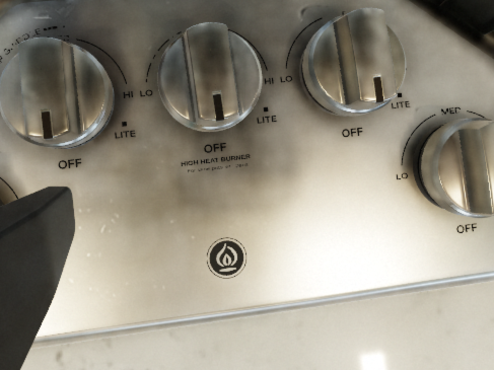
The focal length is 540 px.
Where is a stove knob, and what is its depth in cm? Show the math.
Position in the image: (227, 86)
Endpoints: (172, 42), (246, 115)
Apparent span = √((246 − 172)² + (115 − 42)²) = 104 px
Physical span ≈ 4.2 cm
Distance from the camera = focal length × physical span ÷ apparent span = 540 × 4.2 ÷ 104 = 21.8 cm
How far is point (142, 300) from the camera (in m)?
0.23
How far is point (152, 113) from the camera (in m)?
0.24
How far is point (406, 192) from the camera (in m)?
0.25
